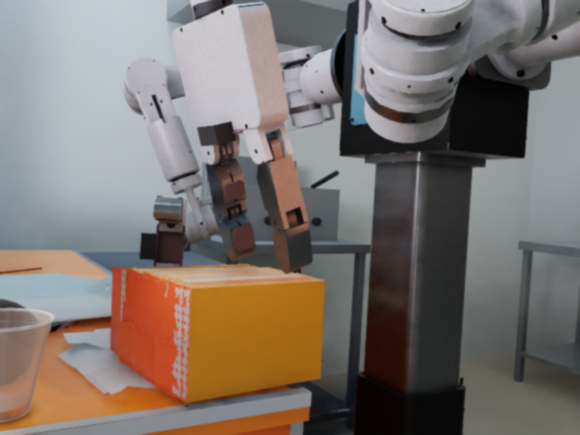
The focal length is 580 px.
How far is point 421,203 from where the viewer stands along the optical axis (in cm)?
93.2

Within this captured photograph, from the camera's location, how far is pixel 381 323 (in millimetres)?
998

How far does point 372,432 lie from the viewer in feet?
3.271

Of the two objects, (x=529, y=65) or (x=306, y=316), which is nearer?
(x=306, y=316)

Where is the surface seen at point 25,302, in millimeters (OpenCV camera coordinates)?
(-448, 144, 987)

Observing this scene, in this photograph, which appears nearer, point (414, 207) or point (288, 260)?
point (288, 260)

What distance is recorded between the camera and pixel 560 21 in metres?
0.544

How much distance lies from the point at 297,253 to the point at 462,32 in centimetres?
28.7

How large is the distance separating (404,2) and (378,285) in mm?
621

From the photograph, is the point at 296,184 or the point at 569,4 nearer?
the point at 569,4

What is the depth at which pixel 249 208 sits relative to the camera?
2.458 meters

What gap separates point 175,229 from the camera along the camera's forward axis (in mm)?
895

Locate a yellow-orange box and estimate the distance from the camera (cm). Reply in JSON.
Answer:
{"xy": [246, 343], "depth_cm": 61.7}

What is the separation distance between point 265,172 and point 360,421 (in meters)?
0.594

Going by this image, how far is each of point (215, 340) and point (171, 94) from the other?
78.5 centimetres

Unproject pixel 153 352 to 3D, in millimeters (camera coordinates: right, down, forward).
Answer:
(-149, 148, 634)

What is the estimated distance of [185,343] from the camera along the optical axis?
58.3cm

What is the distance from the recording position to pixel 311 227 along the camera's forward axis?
2615mm
